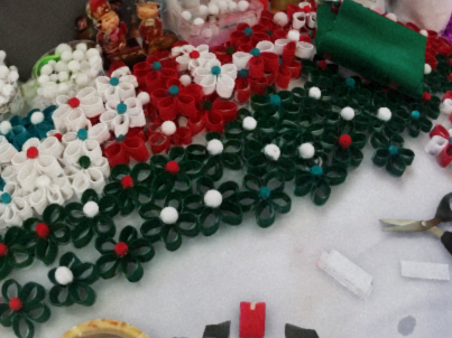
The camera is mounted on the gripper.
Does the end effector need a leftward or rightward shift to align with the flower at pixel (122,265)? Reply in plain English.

To center on the flower at pixel (122,265), the arm must translate left.

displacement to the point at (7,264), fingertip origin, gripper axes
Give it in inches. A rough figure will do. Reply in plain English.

In gripper coordinates, the offset from the fingertips to the point at (7,264) is 8 inches left, 1 inch up and 1 inch forward.

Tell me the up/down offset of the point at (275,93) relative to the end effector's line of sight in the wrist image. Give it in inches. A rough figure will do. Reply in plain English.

Measured in the wrist cam image, the point at (275,93)'s vertical distance from the end effector's aim line is 8 inches up.

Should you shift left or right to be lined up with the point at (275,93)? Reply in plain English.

The lateral correction needed for the point at (275,93) is to the right.

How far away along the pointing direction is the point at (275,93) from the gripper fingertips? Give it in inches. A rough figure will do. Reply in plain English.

Projected onto the approach axis, the distance from the fingertips to the point at (275,93) comes to 5 inches.

